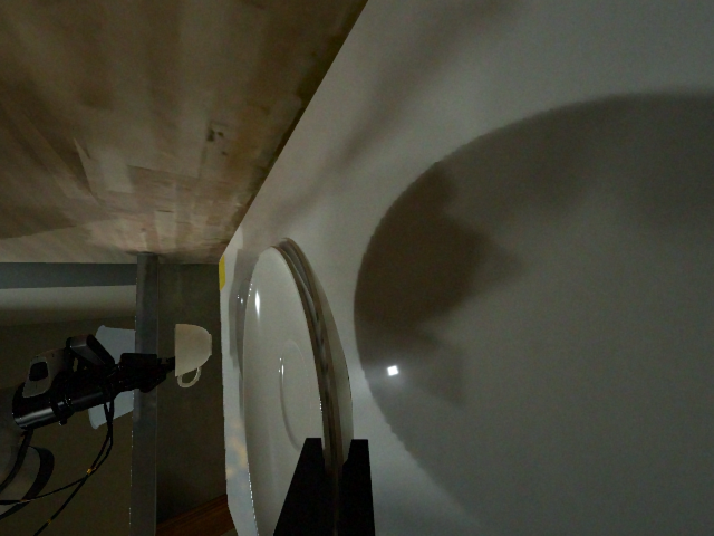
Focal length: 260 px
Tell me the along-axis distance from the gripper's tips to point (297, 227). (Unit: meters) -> 0.194 m.
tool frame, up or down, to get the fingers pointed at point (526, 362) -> It's up in the gripper's frame.
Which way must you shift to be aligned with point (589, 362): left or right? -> right
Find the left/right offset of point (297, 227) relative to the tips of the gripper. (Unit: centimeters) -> 5.7 cm to the left or so.
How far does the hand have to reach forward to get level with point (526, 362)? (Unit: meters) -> Close to 0.021 m.
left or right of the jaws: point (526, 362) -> Going by the photo, right.
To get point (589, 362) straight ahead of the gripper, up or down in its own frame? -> Move up.
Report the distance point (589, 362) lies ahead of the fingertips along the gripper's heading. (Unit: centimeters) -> 0.6 cm or so.
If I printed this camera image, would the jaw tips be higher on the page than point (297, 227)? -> No.
